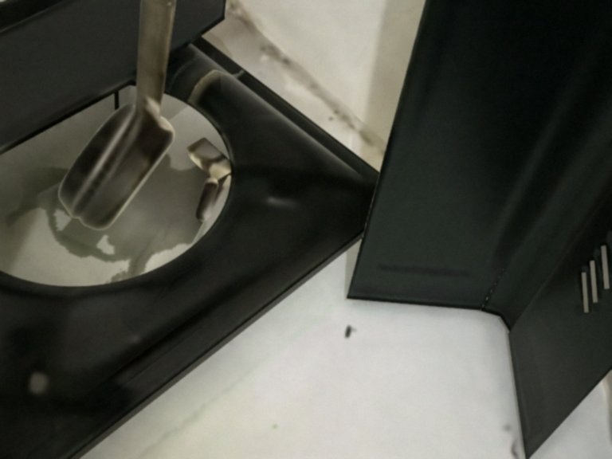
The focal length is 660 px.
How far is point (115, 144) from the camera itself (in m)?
0.268

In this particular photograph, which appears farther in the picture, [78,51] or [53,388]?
[78,51]

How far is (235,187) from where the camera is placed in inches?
10.86

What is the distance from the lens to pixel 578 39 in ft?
0.654

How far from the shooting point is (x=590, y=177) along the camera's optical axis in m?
0.239

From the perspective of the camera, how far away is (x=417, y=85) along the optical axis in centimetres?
21.2

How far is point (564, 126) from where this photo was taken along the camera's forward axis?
225 mm

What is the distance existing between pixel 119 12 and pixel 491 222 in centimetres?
20.3

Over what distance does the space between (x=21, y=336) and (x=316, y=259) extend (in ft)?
0.373

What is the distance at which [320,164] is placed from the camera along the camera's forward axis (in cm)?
28.6

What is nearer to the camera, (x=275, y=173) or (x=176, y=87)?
(x=275, y=173)

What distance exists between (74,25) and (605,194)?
0.246 m

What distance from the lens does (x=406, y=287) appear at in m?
0.293

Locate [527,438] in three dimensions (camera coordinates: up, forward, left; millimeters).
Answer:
(-85, 267, -90)

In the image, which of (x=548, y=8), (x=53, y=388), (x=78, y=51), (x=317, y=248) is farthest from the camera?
(x=78, y=51)

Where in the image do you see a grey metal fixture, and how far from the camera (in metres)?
[111, 174], 0.268 metres

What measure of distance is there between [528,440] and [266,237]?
0.439 ft

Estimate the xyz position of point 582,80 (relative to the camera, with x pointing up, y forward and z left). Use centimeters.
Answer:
(4.8, 21.1, -8.9)
